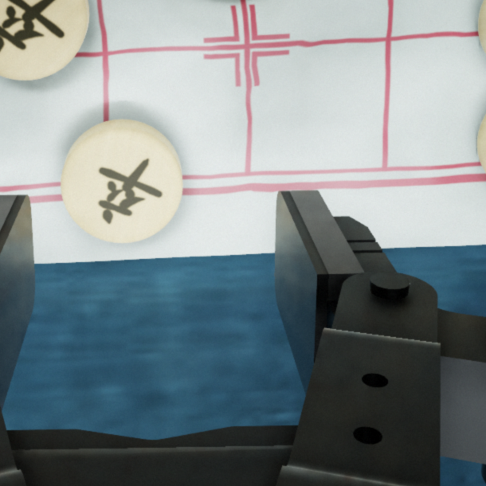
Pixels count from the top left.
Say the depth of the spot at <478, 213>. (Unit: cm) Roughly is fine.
19 centimeters
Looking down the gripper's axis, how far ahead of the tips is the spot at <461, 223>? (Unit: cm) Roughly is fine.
4 centimeters
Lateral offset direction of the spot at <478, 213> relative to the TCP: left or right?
right
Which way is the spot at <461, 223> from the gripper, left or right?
right
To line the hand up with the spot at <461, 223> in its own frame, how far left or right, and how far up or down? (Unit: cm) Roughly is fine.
7 centimeters to the right / 1 centimeter down
